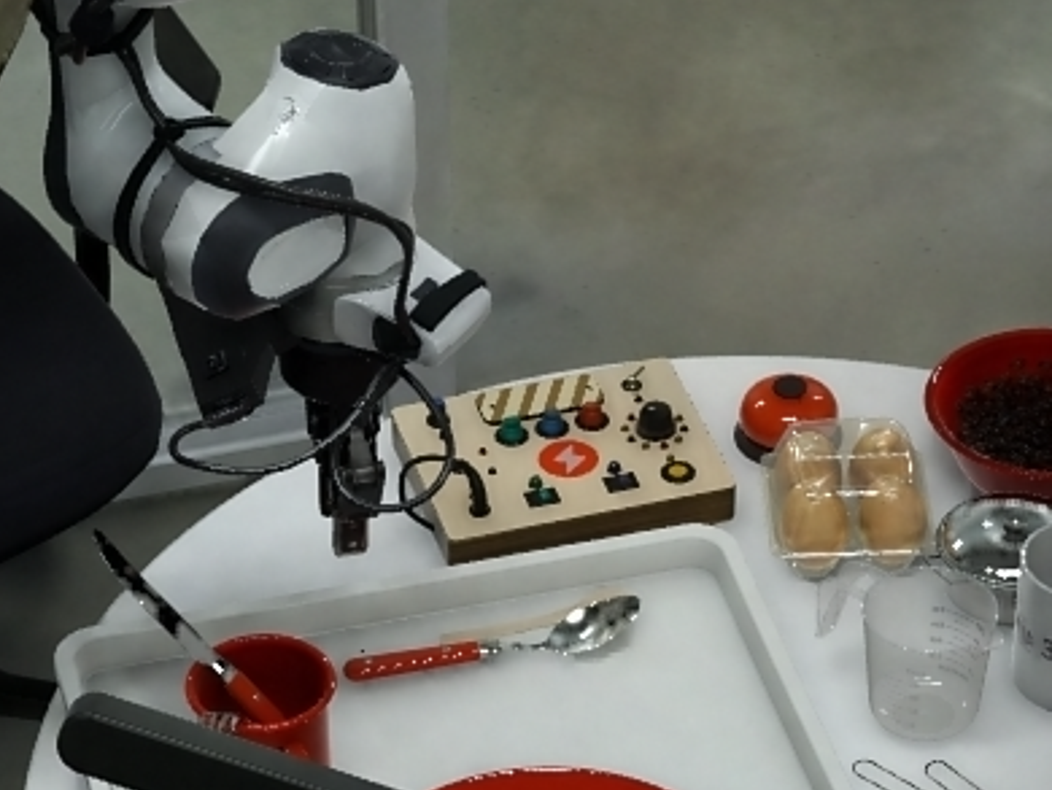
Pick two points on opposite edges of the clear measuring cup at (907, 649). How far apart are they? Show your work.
True size ≈ 10.7 cm
Opposite edges: (902, 738), (913, 566)
Size in the image = √((913 − 902)² + (738 − 566)²) = 172 px
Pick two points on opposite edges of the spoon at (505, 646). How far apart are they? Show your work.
True size ≈ 18.1 cm
Opposite edges: (354, 682), (633, 616)
Size in the image = √((633 − 354)² + (682 − 616)²) = 287 px
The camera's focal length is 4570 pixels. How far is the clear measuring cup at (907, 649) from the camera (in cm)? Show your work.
Depth = focal length × true size ÷ size in the image = 4570 × 10.7 ÷ 172 = 284.3 cm
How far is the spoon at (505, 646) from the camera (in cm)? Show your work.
Depth = focal length × true size ÷ size in the image = 4570 × 18.1 ÷ 287 = 288.2 cm
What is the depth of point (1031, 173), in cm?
453.0
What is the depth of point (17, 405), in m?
3.571
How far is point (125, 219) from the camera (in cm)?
259.4
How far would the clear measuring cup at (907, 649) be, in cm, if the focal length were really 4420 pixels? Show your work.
Depth = focal length × true size ÷ size in the image = 4420 × 10.7 ÷ 172 = 275.0 cm
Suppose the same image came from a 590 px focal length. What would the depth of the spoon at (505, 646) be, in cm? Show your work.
Depth = focal length × true size ÷ size in the image = 590 × 18.1 ÷ 287 = 37.2 cm
